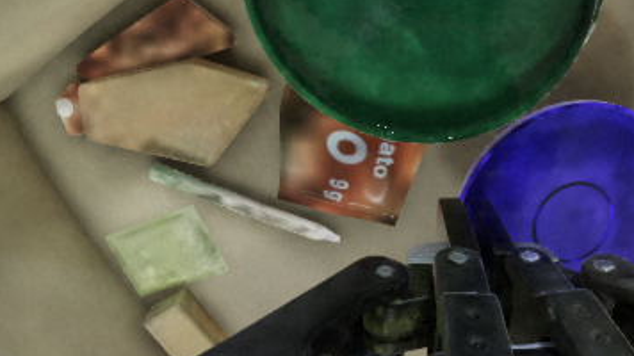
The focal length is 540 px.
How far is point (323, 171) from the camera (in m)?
0.207
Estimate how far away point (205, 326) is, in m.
0.228
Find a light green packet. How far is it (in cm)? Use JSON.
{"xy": [148, 266], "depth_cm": 22.3}
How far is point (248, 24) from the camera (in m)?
0.193
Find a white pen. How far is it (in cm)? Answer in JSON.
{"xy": [200, 191], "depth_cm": 20.7}
